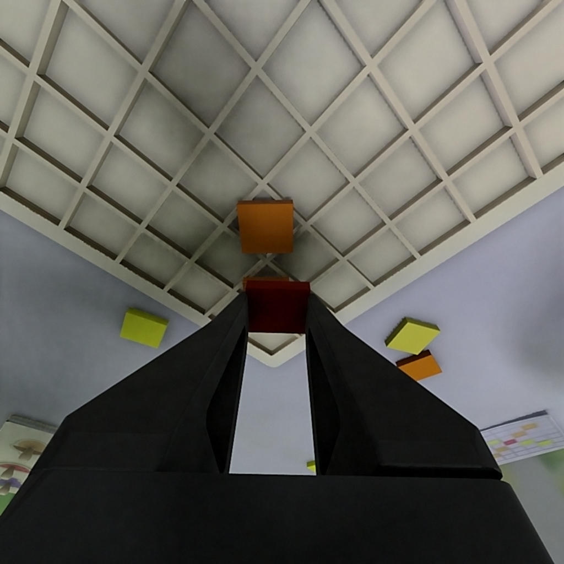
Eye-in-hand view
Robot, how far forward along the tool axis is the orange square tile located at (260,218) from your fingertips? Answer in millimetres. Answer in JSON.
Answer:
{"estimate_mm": 30}
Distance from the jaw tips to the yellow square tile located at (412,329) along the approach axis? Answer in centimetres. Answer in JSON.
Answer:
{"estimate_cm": 3.6}
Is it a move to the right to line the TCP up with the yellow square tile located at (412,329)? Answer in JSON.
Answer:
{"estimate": true}
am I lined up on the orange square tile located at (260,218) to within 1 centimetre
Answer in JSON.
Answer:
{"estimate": false}
